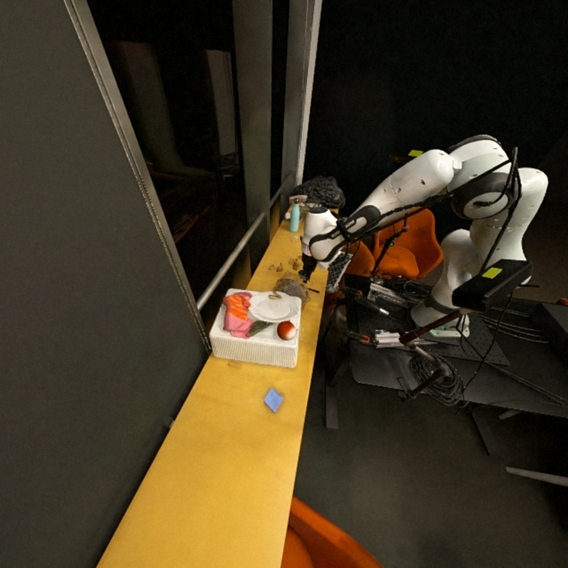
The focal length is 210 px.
The spot at pixel column 348, row 419: how much farther than the spot at pixel column 65, row 36?
Answer:
1.148m
i need the depth for the white paper plate at column 281, row 311
Answer:
0.925m
The spot at pixel column 269, row 421 is how far from the camera?
Answer:
0.791m
Compare the depth of the spot at pixel column 185, row 417 and the spot at pixel column 496, row 180. Which is farther?
Answer:
the spot at pixel column 185, row 417
If you measured from the camera, would the spot at pixel column 509, row 506 or the spot at pixel column 318, row 240 be closer?
Answer:
the spot at pixel column 318, row 240
Length of the straight line joining the spot at pixel column 509, row 506 and the white paper plate at column 281, row 311?
Answer:
1.727m
